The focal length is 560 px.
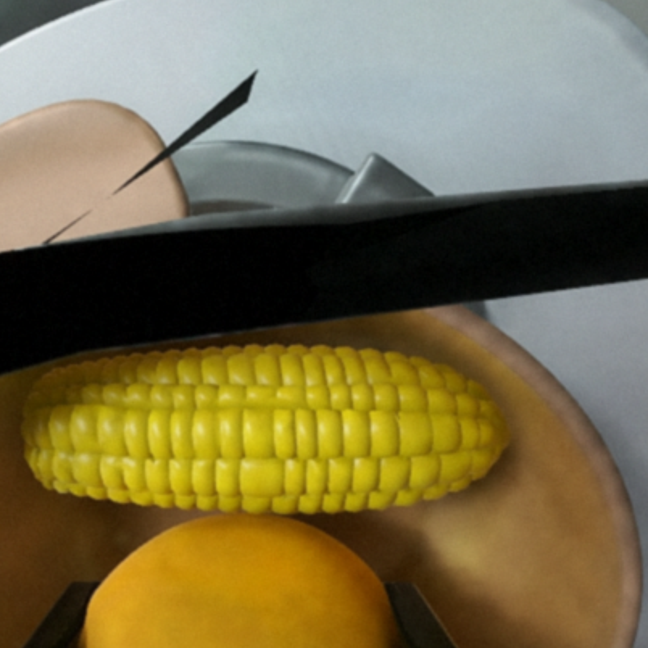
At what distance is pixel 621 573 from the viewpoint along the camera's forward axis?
0.273 ft

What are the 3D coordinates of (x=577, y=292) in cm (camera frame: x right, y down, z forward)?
(6.4, -0.8, 15.5)

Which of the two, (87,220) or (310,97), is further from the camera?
(310,97)

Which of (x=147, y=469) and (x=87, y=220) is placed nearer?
(x=87, y=220)

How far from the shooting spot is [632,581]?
0.082 metres

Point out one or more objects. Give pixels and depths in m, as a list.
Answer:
- maize (197, 426): 0.091 m

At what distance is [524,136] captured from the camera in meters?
0.143

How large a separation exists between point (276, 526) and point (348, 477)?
0.057 feet

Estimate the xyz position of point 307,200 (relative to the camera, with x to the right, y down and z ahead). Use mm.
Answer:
(-5, -28, 133)

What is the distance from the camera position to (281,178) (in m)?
0.131

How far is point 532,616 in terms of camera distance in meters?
0.108

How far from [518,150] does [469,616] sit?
10.7cm

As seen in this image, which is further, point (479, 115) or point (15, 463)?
point (479, 115)

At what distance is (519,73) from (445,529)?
4.15 inches

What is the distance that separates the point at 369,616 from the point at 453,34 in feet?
0.402

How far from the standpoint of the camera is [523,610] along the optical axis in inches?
4.34

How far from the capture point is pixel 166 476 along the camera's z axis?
0.092 meters

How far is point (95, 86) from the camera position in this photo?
0.436ft
